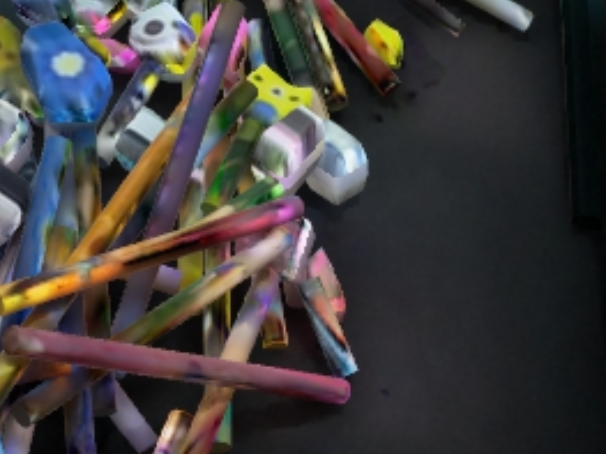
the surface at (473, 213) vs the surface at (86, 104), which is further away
the surface at (473, 213)
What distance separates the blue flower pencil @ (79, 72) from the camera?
49.6 cm
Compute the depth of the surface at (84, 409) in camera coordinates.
47.0 cm
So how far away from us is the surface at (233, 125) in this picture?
55.6 cm
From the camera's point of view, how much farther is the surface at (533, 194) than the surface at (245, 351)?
8.9 cm
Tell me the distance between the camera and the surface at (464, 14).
62.1 cm
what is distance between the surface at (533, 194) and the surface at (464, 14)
7.4 cm
